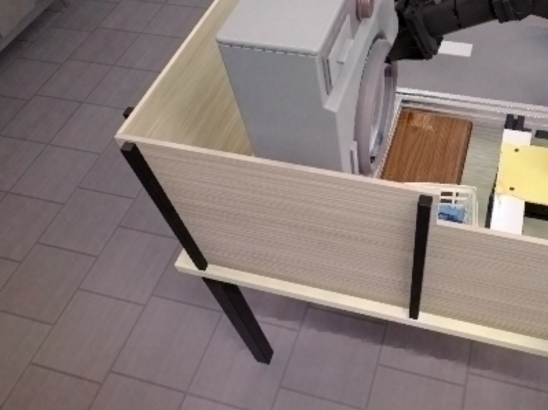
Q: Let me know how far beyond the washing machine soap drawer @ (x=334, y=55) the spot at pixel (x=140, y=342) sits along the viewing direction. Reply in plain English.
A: Estimated 50 inches.
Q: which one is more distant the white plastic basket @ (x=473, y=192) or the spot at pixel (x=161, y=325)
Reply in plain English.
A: the spot at pixel (x=161, y=325)
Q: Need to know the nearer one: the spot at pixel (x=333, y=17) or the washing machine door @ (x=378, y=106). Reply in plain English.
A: The spot at pixel (x=333, y=17), by the look of it.
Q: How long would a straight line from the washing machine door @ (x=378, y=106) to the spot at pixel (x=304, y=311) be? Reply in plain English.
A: I'd say 43 inches.
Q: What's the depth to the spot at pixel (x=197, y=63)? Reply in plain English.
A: Looks like 41 inches.
